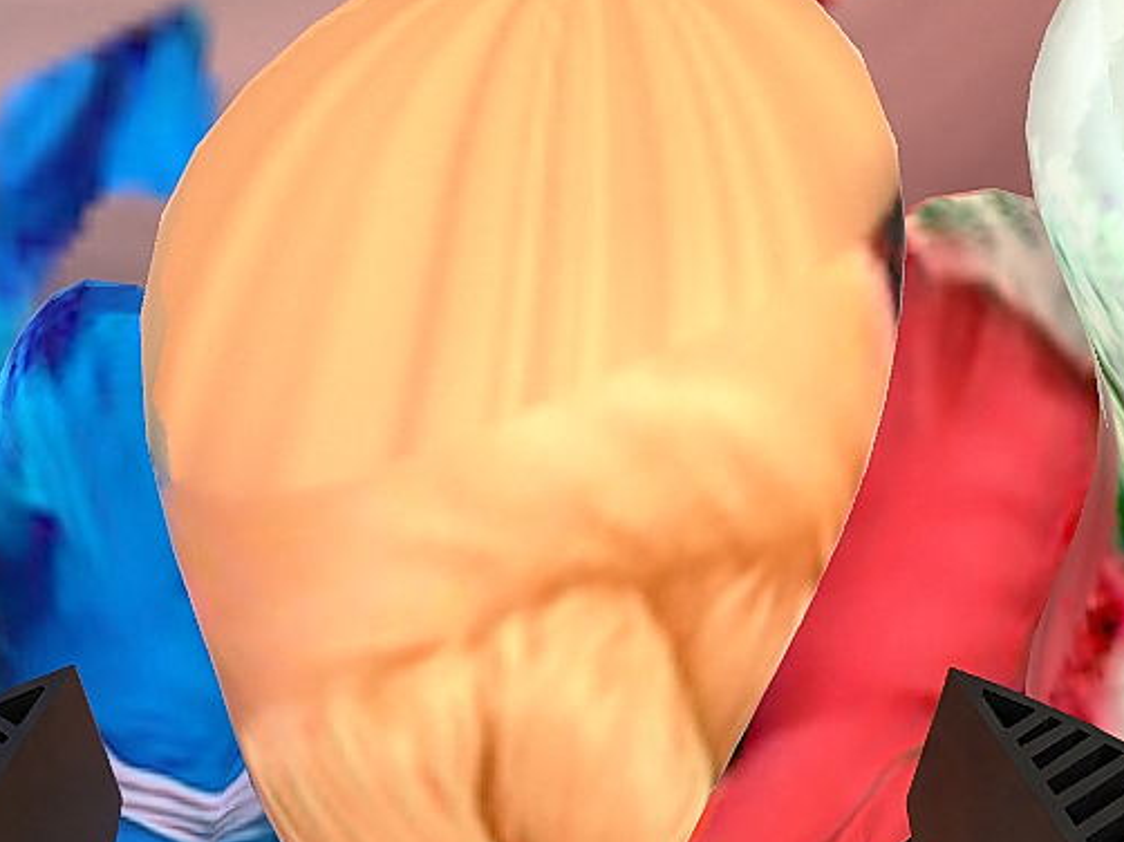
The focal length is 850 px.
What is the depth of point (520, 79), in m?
0.081
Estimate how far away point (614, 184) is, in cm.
8.2
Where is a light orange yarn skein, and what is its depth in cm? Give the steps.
Position in the image: (643, 323)
Edge pixels: (145, 418), (879, 418)
Apparent size = 879 − 145 = 734 px
True size ≈ 7.9 cm
Distance from the camera = focal length × true size ÷ apparent size = 850 × 7.9 ÷ 734 = 9.1 cm
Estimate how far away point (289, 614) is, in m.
0.088
